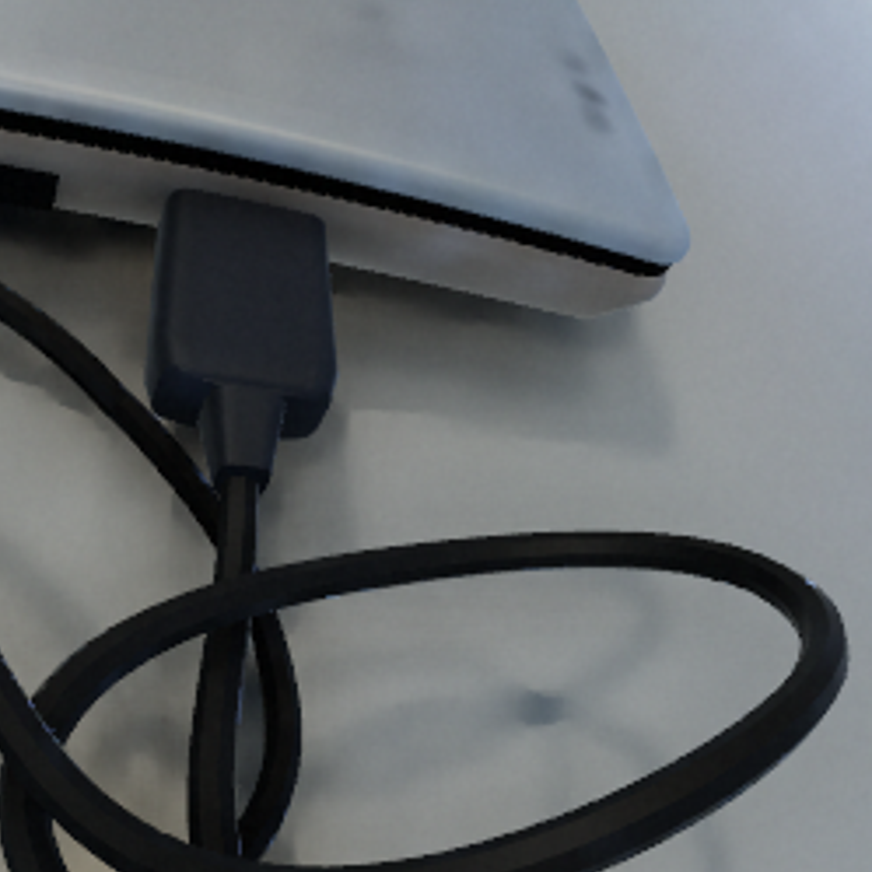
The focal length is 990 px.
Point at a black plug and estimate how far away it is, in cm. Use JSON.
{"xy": [225, 358], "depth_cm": 7.3}
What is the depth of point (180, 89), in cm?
8.0
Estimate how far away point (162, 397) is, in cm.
7.4
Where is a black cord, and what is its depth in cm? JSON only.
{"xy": [733, 765], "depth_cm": 3.9}
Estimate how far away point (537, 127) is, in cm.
9.8
